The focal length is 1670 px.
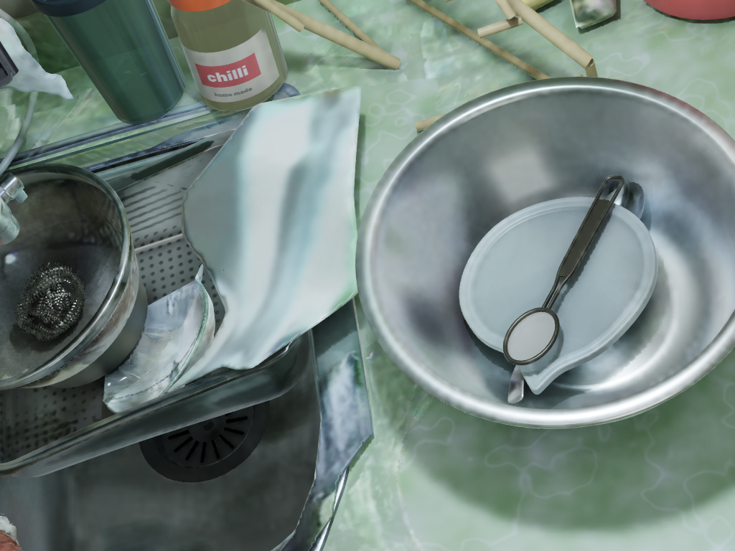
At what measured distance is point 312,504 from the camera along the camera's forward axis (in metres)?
1.067

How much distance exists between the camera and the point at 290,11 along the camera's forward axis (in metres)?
1.219

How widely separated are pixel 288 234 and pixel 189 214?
0.301 ft

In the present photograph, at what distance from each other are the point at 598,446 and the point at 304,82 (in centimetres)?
40.1

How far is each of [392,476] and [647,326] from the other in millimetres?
191

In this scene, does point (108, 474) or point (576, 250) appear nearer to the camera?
point (576, 250)

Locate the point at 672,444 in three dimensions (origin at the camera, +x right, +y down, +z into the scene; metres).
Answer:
(0.188, 0.104, 1.029)

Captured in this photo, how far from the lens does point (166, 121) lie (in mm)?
1301

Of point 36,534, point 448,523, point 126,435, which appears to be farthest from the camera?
point 36,534

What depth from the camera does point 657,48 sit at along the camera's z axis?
1207 millimetres

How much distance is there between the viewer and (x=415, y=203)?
111.0 centimetres

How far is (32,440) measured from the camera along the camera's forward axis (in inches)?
48.76

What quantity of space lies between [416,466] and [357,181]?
0.243 m

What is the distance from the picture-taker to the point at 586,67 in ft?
3.742

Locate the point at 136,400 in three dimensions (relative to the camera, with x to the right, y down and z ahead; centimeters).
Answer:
(-16.7, 9.0, 120.2)

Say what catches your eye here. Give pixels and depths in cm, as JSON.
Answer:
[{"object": "dark green container", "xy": [127, 67], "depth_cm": 124.0}, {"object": "utensil", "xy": [527, 329], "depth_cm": 106.8}, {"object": "white sheet", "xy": [302, 232], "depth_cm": 116.6}, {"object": "thin hose", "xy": [16, 145], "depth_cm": 130.6}, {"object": "grey steel wool scrubber", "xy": [44, 305], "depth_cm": 121.8}, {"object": "beige rack", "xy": [568, 44], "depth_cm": 113.6}]

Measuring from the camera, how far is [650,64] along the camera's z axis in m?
1.200

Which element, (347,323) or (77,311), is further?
(77,311)
